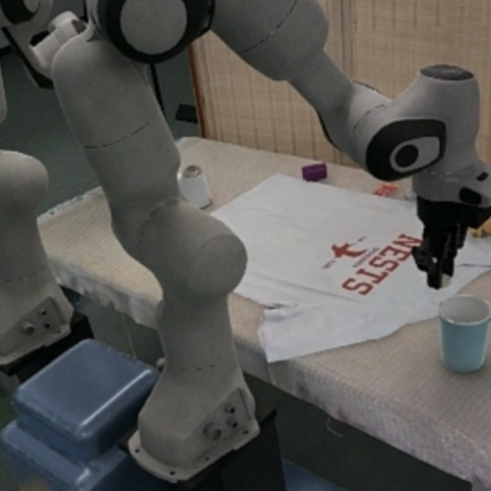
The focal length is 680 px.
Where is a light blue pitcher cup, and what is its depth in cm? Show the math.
Position in the image: (457, 316)
Edge pixels: (475, 296), (480, 365)
Size in the image = √((480 − 475)² + (365 − 296)²) = 69 px
Physical size ≈ 11.3 cm
Distance from the camera = focal length × physical size ÷ size in the image = 680 × 11.3 ÷ 69 = 111.4 cm
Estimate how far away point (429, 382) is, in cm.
111.7
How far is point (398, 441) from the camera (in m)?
1.11
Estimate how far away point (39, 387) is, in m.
1.24
